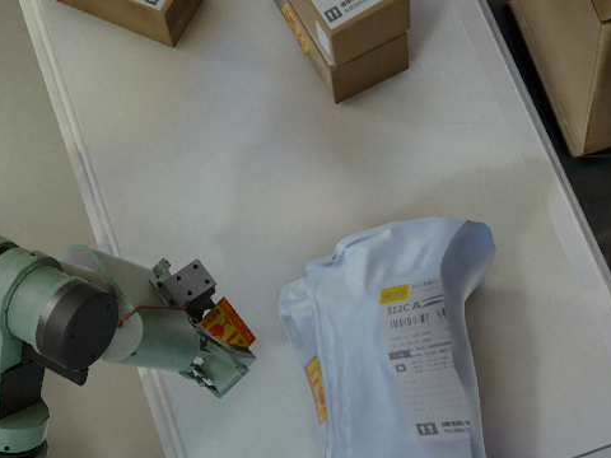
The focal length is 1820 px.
Q1. How far does the pale blue plastic mailer bag at 377,355 lie from the point of view of this shot?
A: 1.0 m
B: 1.4 m
C: 0.6 m
A1. B

Q2. How distant is the pale blue plastic mailer bag at 377,355 from the yellow warning sticker at 302,36?
A: 0.4 m
B: 0.5 m
C: 0.2 m
A2. A

Q3. Depth of the surface at 365,407 minus depth of the surface at 23,417?
A: 0.1 m
B: 0.6 m
C: 0.2 m
D: 0.3 m
A3. C

Q4. is the brown box at 386,68 nearer to camera compared to the surface at 29,224
A: Yes
B: No
A4. A

